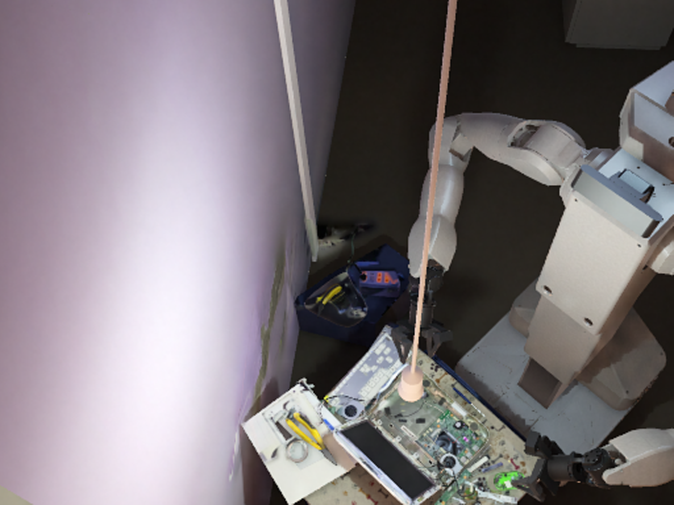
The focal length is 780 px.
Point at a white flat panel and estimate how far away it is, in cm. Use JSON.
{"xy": [295, 485], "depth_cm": 193.9}
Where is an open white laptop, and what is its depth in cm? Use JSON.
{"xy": [392, 450], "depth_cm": 192.4}
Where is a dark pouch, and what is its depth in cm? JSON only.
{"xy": [337, 309], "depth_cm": 265.5}
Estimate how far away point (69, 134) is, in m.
0.928
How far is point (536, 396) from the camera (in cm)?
251.4
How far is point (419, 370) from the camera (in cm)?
122.3
